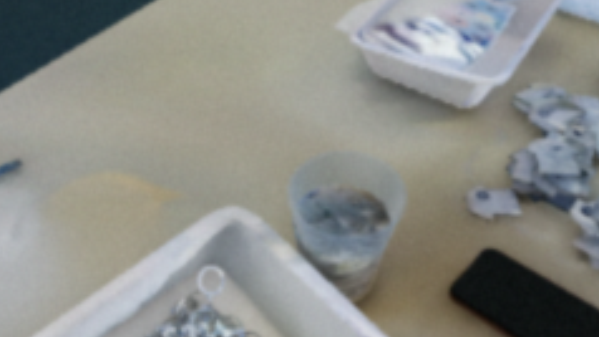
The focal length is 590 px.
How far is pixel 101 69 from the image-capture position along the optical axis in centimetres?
85.3

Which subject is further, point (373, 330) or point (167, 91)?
point (167, 91)

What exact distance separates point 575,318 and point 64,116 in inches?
24.83

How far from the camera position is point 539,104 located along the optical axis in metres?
0.765

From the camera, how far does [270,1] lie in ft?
3.158

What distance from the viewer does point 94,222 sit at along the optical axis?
0.656m

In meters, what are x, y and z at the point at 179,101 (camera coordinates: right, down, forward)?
(-0.167, -0.093, 0.799)

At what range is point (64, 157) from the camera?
728 mm

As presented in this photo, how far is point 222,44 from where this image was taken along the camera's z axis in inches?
34.94

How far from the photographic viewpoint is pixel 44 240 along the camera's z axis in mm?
638

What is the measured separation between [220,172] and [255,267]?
0.587 ft

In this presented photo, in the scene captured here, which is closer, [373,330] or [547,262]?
[373,330]

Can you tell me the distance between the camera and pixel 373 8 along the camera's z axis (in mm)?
802

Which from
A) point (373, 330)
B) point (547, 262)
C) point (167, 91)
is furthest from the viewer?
point (167, 91)

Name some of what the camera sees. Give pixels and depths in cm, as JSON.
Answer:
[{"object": "black phone", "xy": [552, 333], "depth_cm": 56.7}, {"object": "translucent cylinder container", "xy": [351, 220], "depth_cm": 55.0}]

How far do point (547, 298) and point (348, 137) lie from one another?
27.4 cm

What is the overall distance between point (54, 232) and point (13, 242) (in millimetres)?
48

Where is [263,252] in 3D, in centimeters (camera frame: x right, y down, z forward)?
(-3.7, 7.7, 54.9)
